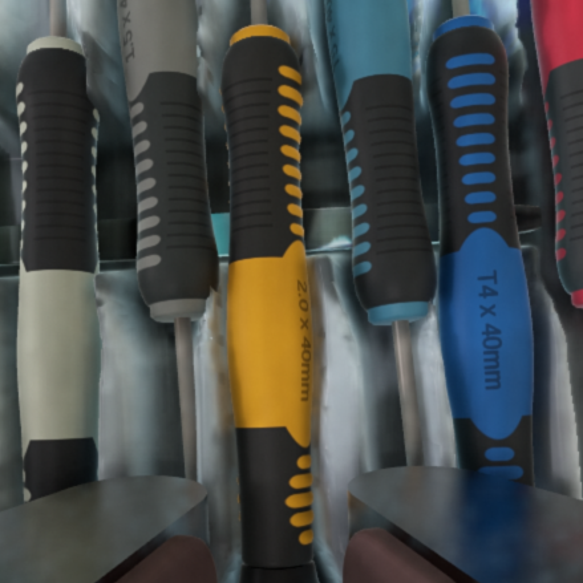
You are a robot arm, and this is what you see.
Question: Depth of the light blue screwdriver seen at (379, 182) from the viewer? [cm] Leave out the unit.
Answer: 11.2

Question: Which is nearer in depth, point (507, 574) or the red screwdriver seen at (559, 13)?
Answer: point (507, 574)

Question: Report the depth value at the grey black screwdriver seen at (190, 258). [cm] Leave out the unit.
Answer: 10.9

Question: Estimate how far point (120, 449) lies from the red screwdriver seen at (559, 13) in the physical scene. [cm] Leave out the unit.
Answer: 9.6

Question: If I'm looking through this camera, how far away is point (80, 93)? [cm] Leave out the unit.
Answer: 11.5

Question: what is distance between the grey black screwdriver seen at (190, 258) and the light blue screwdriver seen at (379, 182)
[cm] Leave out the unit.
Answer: 3.1

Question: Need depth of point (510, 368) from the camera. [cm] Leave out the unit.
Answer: 10.7

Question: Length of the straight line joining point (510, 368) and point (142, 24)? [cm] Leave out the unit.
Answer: 7.7

